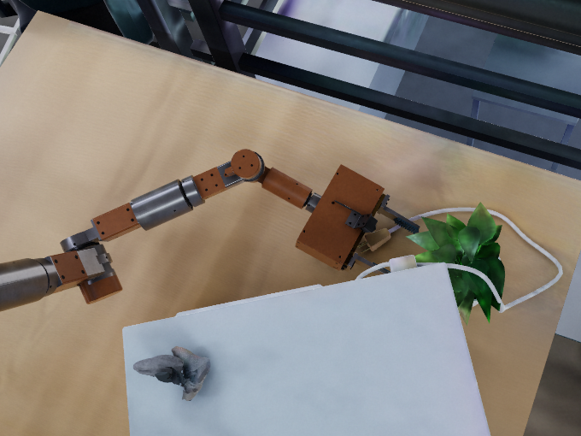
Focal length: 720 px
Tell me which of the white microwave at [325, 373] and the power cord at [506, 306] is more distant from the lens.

The power cord

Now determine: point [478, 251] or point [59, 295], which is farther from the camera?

Point [59, 295]

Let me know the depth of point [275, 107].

145.2 cm

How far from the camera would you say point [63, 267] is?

113.1 cm

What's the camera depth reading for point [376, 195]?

123.4 cm

